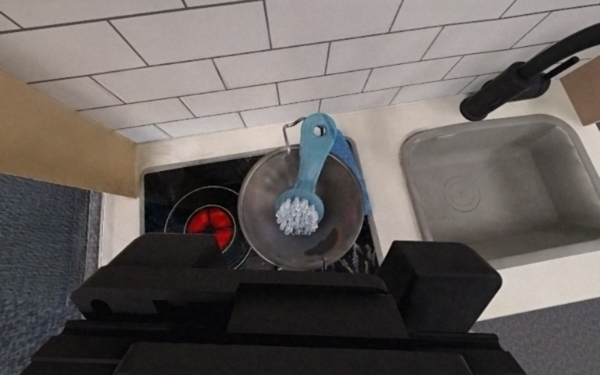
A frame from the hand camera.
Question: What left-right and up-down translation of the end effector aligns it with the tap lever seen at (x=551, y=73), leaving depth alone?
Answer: Go 27.5 cm to the right and 13.6 cm up.

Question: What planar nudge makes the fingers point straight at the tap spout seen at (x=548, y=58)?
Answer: Just 23.2 cm to the right and 14.8 cm up.

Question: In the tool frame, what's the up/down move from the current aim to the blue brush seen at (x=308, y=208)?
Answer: Looks like 4.1 cm up.

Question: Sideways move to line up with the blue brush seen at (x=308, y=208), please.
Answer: Approximately 0.8 cm to the right.

